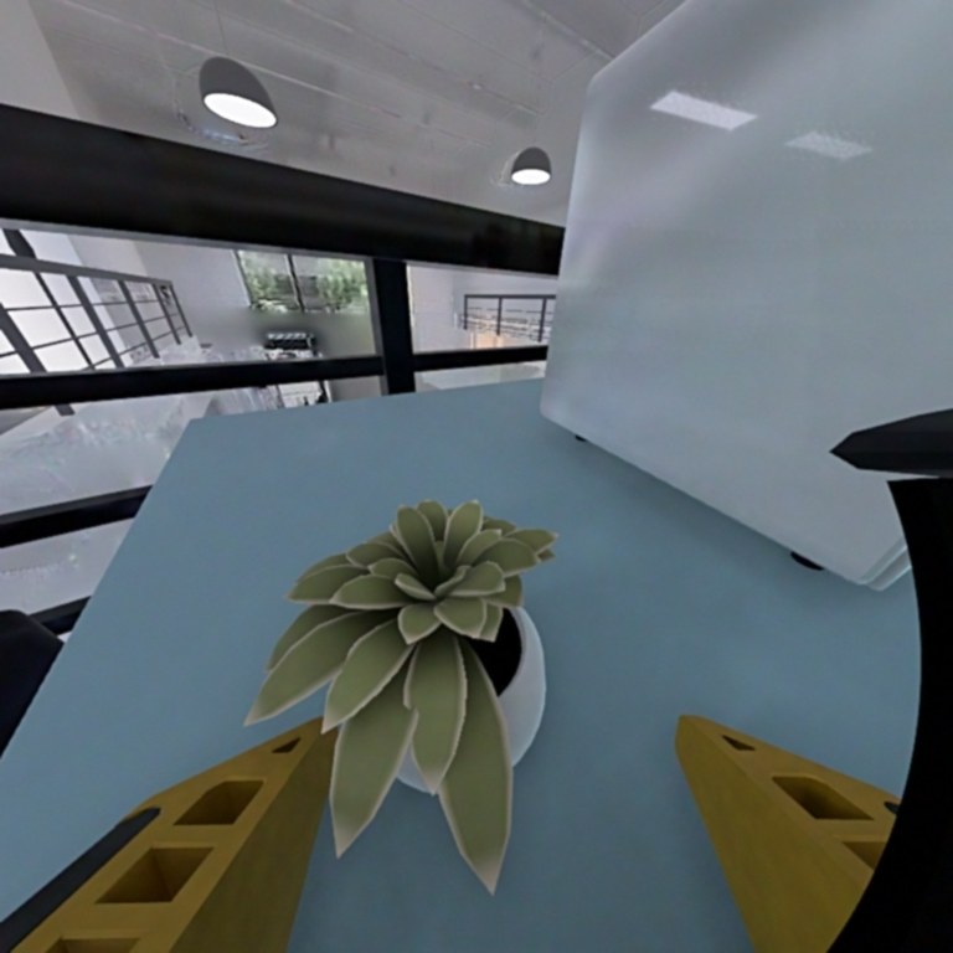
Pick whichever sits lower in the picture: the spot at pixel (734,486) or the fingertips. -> the fingertips
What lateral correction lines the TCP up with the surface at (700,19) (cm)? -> right 10.2
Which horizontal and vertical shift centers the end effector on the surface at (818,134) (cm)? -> right 13.0 / up 19.6
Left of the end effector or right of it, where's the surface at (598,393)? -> right
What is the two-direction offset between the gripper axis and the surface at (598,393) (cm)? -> right 9.3 / up 9.7
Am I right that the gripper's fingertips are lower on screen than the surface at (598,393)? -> yes
